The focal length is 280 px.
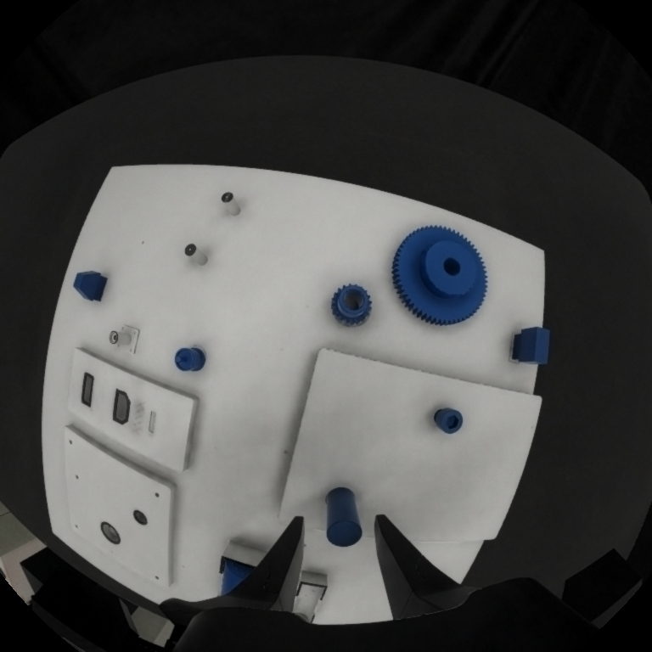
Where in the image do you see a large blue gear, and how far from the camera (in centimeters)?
(451,283), 14.5 centimeters

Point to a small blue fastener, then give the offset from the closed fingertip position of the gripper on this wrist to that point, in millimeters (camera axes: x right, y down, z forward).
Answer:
[448,416], offset (56, -48, 17)

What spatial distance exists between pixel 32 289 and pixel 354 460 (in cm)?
33.5

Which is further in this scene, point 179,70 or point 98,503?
point 179,70

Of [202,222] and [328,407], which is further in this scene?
[202,222]

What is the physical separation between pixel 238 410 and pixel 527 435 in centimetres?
18.5

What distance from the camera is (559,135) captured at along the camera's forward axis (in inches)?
7.73

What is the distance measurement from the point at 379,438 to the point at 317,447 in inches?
1.30

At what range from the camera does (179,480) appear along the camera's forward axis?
15.0 cm

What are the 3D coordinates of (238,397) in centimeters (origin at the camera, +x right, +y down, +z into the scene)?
(-5.1, 4.2, 15.8)

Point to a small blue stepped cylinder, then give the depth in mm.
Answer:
(189, 362), 147 mm

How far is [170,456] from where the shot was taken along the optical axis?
0.473 feet

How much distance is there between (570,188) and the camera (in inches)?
7.31

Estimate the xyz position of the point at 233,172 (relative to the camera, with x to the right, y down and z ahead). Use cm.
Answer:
(-6.7, -11.1, 17.6)

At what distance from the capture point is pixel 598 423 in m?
0.158

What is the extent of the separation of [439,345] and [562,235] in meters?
0.169

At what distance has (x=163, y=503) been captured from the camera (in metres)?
0.139

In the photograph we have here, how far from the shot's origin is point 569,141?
0.643 ft

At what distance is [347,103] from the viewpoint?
0.193m

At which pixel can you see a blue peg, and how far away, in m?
(344, 499), 0.123 m

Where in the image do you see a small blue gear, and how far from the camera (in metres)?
[357, 290], 0.144 metres

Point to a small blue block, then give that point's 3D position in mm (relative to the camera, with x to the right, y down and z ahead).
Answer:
[87, 282], at (-167, -31, 146)

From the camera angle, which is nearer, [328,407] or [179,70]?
[328,407]
